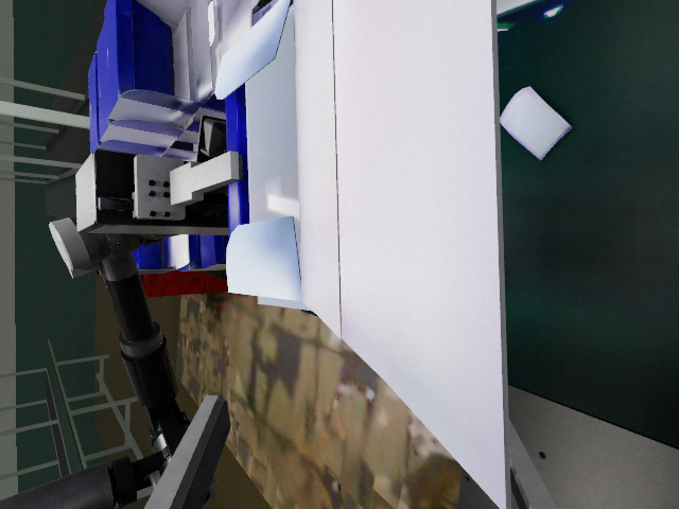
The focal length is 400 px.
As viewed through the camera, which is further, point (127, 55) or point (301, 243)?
point (127, 55)

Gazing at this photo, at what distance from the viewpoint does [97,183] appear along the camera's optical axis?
0.238 m

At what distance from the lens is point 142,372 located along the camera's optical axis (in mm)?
511

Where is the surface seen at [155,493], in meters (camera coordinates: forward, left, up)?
(0.102, 0.046, -0.060)

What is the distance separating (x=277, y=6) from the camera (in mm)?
164

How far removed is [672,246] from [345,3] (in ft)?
1.100

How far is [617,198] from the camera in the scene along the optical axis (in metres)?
0.319

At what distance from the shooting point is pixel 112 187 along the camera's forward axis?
243 millimetres

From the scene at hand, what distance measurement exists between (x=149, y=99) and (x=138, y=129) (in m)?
0.079

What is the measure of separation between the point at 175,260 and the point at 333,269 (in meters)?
0.708

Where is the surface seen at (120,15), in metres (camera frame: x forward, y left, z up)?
(0.405, 0.217, 0.238)

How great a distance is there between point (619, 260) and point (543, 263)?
61 millimetres

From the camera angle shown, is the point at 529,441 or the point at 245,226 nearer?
the point at 245,226

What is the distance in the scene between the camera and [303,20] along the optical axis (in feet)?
0.426

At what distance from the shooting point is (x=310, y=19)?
0.381 ft

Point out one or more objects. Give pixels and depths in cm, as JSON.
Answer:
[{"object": "white paper slip", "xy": [520, 110], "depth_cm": 37.3}]

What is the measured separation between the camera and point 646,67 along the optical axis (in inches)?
11.94

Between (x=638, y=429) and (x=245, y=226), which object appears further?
(x=638, y=429)
